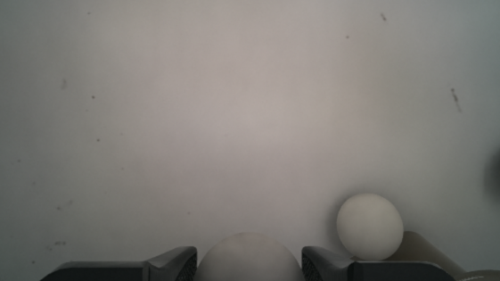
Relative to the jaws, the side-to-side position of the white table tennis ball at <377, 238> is 7 cm right.
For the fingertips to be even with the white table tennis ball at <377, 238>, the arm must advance 8 cm.
